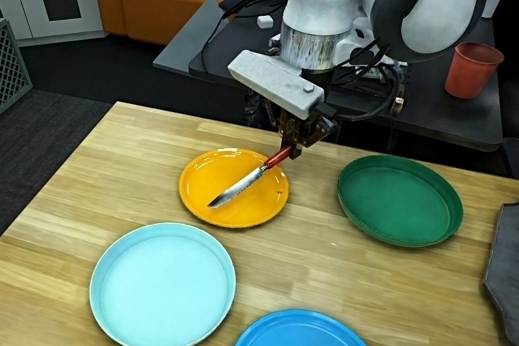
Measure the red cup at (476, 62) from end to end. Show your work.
Physical span ≈ 10.3 cm
Opposite edges: (467, 98), (482, 43)
Span in the image = √((482 - 467)² + (98 - 43)²) = 57 px
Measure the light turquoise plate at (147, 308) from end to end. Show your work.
Physical span ≈ 18.3 cm
Opposite edges: (112, 338), (213, 237)
Span in the image = √((213 - 112)² + (338 - 237)²) = 143 px
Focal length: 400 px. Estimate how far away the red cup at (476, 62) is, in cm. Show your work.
Distance from the camera = focal length · physical span / span in the image = 400 · 10.3 / 57 = 72.3 cm
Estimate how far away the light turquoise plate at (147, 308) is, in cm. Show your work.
Distance from the camera = focal length · physical span / span in the image = 400 · 18.3 / 143 = 51.2 cm
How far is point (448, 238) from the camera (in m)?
0.585
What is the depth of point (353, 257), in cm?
56.0
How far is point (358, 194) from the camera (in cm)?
64.2
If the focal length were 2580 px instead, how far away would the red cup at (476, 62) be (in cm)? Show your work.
Distance from the camera = focal length · physical span / span in the image = 2580 · 10.3 / 57 = 466.2 cm
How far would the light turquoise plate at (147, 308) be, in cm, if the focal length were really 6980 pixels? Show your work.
Distance from the camera = focal length · physical span / span in the image = 6980 · 18.3 / 143 = 893.2 cm
